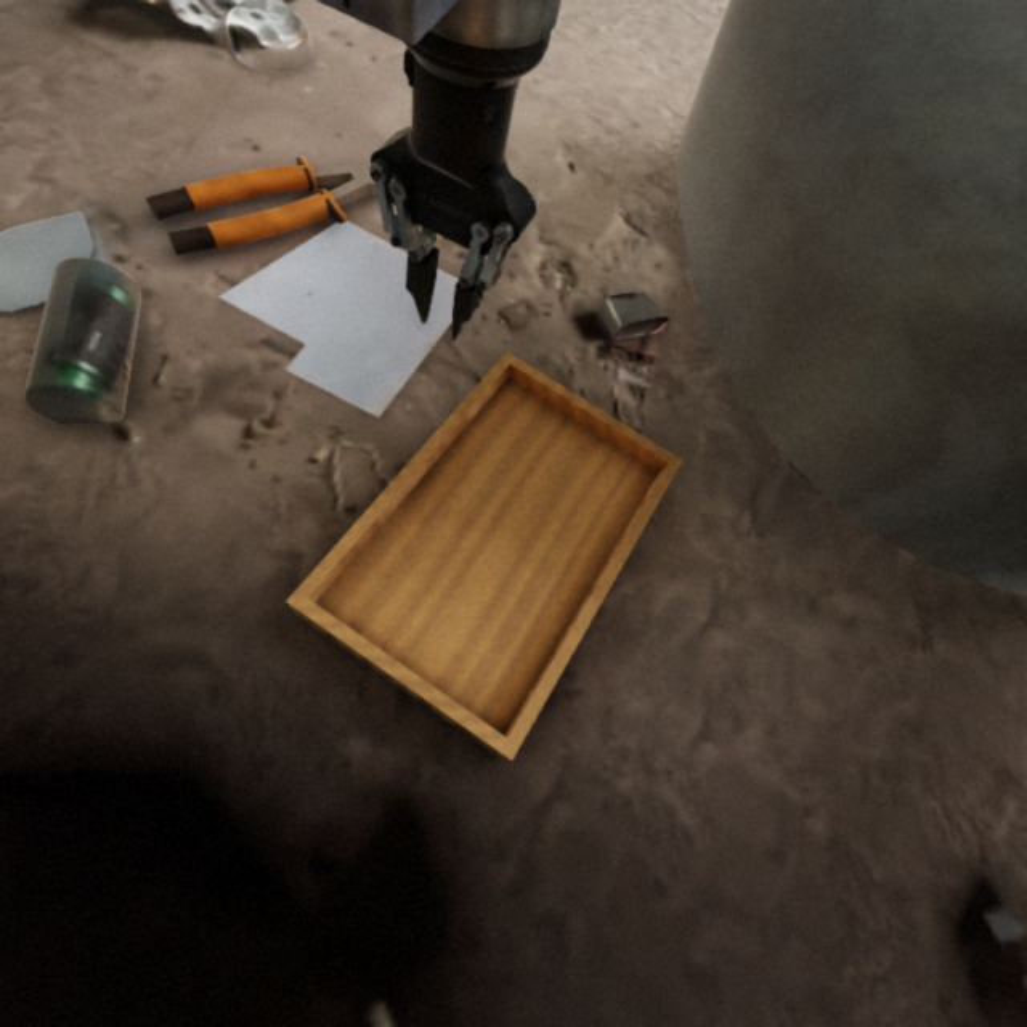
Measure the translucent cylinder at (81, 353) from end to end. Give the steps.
Physical size ≈ 10.9 cm
Edges: (71, 423), (96, 258)
Size in the image = √((96 − 71)² + (423 − 258)²) = 167 px
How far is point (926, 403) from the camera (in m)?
0.264
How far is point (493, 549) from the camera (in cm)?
35.5
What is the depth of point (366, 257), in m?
0.445
